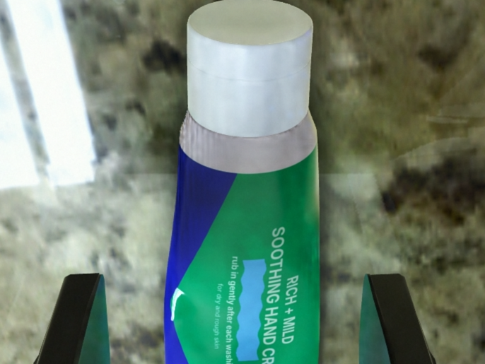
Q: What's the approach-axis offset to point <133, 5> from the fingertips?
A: It's 40 millimeters.
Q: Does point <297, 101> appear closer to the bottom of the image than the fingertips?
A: No.
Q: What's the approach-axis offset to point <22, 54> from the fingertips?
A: It's 40 millimeters.
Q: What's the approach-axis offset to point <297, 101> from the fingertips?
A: It's 18 millimeters.
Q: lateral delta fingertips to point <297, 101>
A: Estimate: 11 millimeters to the right.
